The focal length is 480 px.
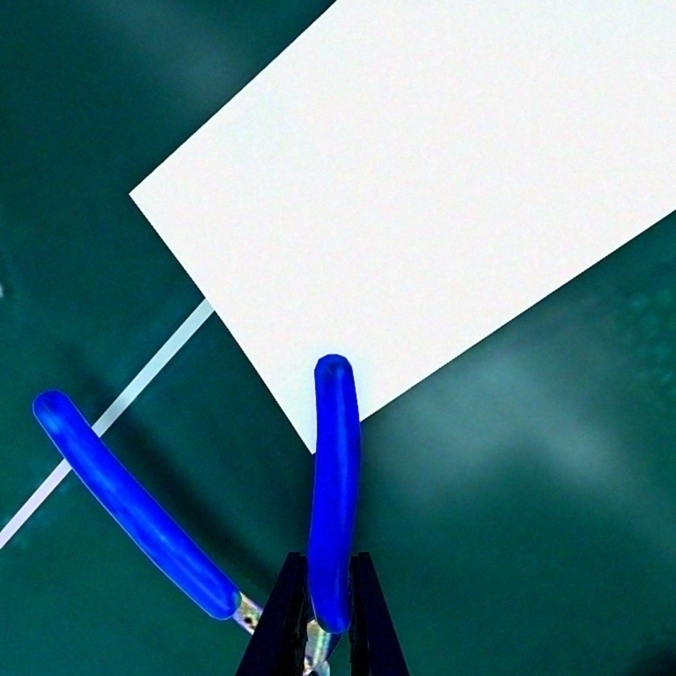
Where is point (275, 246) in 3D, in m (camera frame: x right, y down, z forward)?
(-0.018, -0.026, 0.136)

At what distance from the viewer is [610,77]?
11.7 cm

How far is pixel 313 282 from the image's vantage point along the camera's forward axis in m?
0.138

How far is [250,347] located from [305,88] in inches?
2.88

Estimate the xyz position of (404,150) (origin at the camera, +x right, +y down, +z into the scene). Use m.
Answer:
(0.017, -0.049, 0.125)

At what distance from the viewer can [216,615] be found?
0.152 m

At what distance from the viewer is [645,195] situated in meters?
0.124

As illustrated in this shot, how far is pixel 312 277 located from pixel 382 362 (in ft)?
0.107

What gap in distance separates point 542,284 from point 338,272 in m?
0.057

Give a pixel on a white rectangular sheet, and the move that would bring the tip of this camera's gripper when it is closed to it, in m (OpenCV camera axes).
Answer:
(284,124), offset (-0.011, -0.136, -0.022)

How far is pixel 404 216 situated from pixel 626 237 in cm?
5.9

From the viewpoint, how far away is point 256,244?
136 millimetres

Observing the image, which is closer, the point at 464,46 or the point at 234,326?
the point at 464,46

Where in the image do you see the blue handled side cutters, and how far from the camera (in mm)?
(327, 534), 138 mm

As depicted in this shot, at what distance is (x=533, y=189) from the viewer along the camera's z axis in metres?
0.126

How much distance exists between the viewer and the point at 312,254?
136 mm

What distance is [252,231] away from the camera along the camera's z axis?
0.444 ft

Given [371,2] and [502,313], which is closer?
[371,2]

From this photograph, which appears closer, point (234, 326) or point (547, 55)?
point (547, 55)
